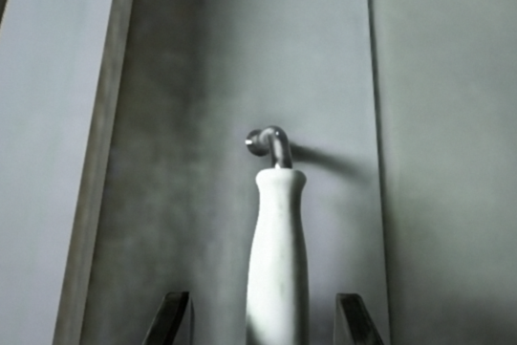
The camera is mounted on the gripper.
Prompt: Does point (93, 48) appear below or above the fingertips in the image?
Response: above

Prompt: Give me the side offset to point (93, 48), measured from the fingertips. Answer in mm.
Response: 56 left

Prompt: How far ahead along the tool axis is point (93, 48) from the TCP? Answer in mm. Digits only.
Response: 23

